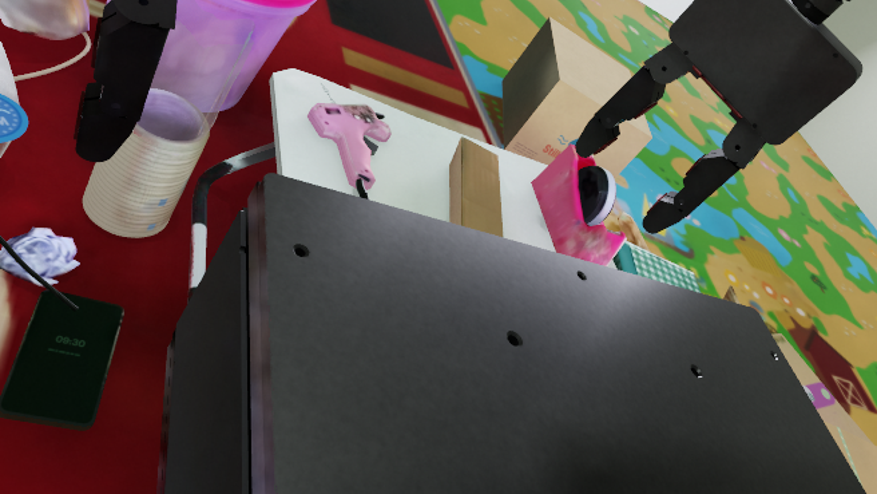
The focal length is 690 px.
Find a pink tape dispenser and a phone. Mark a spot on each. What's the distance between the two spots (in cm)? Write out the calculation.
Pink tape dispenser: at (568, 180), depth ~ 97.9 cm
Phone: at (70, 352), depth ~ 68.4 cm
Gap in the image plane ~ 54.9 cm
Depth gap = 97.9 - 68.4 = 29.5 cm
Distance = sqrt(gap in the image plane**2 + depth gap**2) = sqrt(54.9**2 + 29.5**2) = 62.3 cm
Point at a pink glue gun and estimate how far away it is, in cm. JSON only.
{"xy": [324, 119], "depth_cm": 80.6}
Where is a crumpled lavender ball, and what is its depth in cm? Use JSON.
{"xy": [51, 263], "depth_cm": 72.1}
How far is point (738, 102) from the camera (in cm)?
75.3
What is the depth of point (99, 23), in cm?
48.3
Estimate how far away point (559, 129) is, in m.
1.506
